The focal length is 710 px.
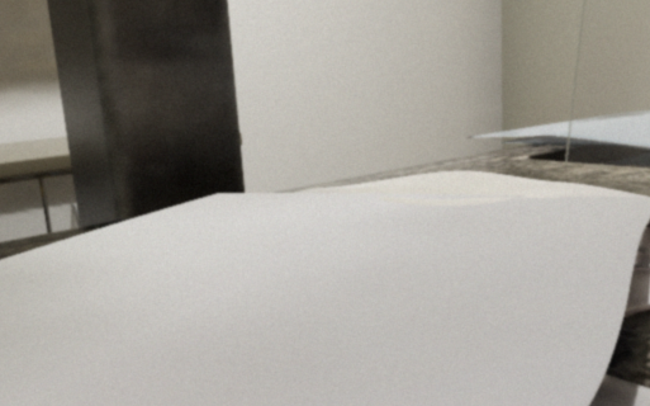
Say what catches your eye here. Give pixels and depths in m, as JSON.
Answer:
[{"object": "light blue sheet", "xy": [540, 131], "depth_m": 0.738}]

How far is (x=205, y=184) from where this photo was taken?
0.720 meters

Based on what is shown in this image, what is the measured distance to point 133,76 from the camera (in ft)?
2.176

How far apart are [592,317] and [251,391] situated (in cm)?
9.6

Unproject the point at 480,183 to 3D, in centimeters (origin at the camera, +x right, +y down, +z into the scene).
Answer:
(8.9, -1.1, 41.0)

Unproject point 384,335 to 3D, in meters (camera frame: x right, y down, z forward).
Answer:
(0.016, 0.036, 0.190)

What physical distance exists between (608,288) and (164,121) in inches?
21.15

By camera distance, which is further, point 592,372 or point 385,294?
point 385,294

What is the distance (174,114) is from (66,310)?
0.481 meters

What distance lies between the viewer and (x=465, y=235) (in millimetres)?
292

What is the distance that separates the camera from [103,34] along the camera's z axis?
64.6 centimetres

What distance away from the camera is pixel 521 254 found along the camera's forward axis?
259mm

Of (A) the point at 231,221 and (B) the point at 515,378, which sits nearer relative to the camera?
(B) the point at 515,378

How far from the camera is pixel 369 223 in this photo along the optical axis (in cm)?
32.4

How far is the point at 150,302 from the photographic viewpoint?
0.759 feet

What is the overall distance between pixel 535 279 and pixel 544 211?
0.105 m

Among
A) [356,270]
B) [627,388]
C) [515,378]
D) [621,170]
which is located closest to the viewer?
[515,378]

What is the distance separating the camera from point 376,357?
0.177 m
